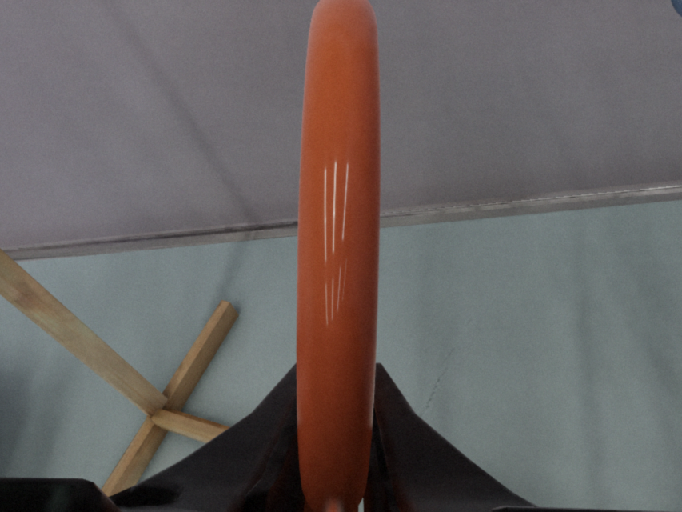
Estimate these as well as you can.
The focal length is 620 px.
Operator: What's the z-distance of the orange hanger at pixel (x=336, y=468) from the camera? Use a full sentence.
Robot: The distance between the camera and the orange hanger at pixel (x=336, y=468) comes out to 2.2 inches.
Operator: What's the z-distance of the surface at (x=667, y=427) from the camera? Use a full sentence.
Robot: The distance between the camera and the surface at (x=667, y=427) comes out to 19.7 inches.
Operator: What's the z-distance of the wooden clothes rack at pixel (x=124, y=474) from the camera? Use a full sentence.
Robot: The distance between the camera and the wooden clothes rack at pixel (x=124, y=474) comes out to 24.4 inches.
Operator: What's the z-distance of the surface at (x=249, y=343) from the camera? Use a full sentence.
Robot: The distance between the camera and the surface at (x=249, y=343) comes out to 27.7 inches.
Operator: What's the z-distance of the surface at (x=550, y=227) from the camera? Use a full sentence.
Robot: The distance between the camera and the surface at (x=550, y=227) comes out to 26.2 inches.
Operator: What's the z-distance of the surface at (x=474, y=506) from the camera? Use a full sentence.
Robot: The distance between the camera and the surface at (x=474, y=506) comes out to 2.7 inches.
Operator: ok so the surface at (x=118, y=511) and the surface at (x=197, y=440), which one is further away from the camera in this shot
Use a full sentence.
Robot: Looking at the surface at (x=118, y=511) and the surface at (x=197, y=440), the one further back is the surface at (x=197, y=440).
